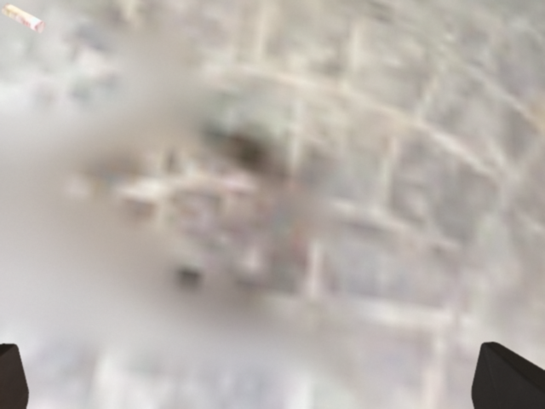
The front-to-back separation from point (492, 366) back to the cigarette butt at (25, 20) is 483mm.
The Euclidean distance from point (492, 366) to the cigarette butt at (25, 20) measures 605mm.
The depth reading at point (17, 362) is 110mm.
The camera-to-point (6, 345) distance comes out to 108mm.
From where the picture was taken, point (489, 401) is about 108mm away.
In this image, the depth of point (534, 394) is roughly 91mm.
